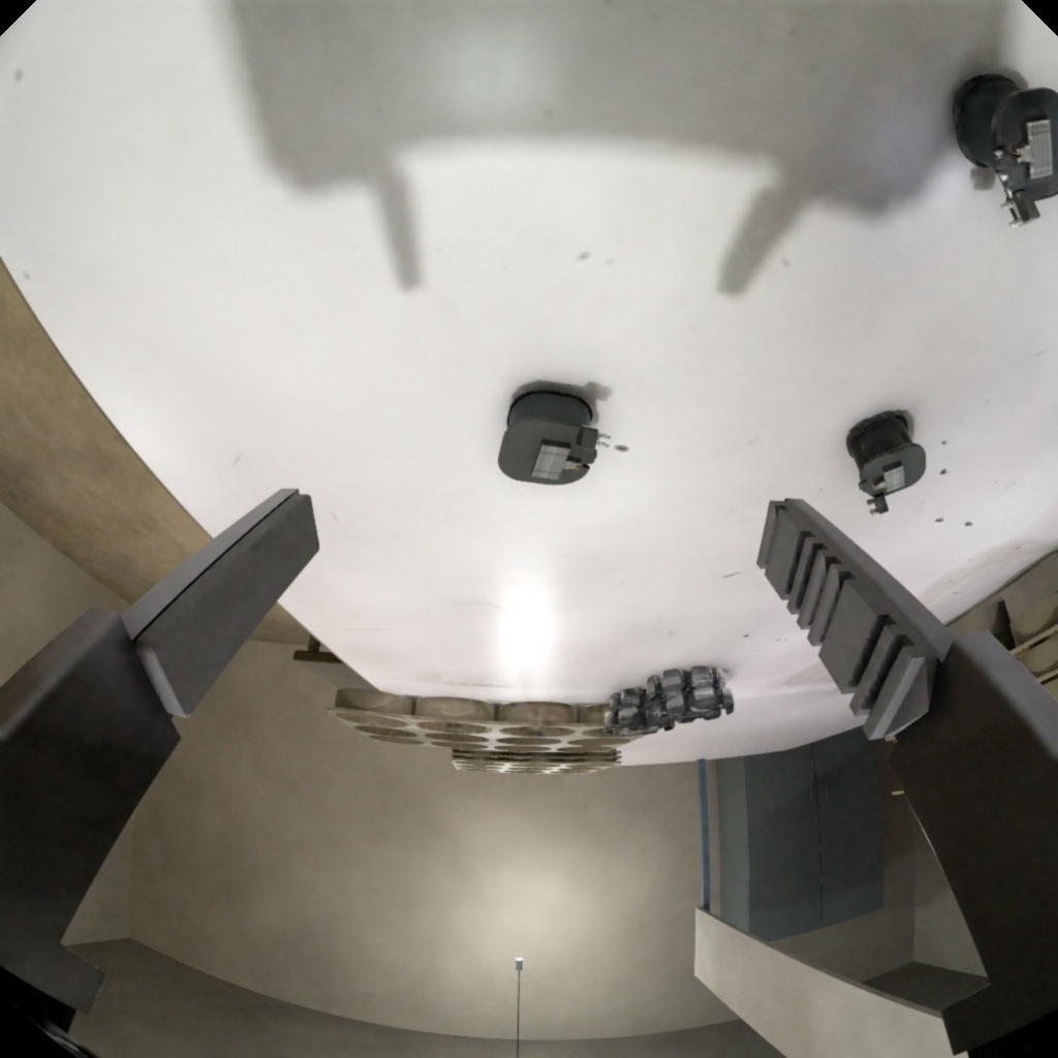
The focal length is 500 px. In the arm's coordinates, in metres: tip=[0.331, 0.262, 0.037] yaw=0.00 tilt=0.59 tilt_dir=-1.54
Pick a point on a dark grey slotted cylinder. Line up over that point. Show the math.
Dark grey slotted cylinder: pixel (684, 709)
Spot straight below the gripper: (539, 262)
Gap right in the image ≈ 0.145 m
Gap up in the image ≈ -0.413 m
Image right, in the arm's axes = (cos(yaw), sin(yaw)) = (cos(0.00), sin(0.00)) = (1.000, 0.000)
Image up, in the arm's axes = (-sin(yaw), cos(yaw)) = (0.000, 1.000)
Move = gap right × image right + gap up × image up = 0.145 × (1.000, 0.000) + (-0.413) × (0.000, 1.000) = (0.145, -0.413) m
Goal = tip + move = (0.331, 0.262) + (0.145, -0.413) = (0.476, -0.151) m
Distance to move = √(0.145² + (-0.413)²) = 0.438 m
Lined up already (within 0.02 m)? 0.438 ≥ 0.02, so no
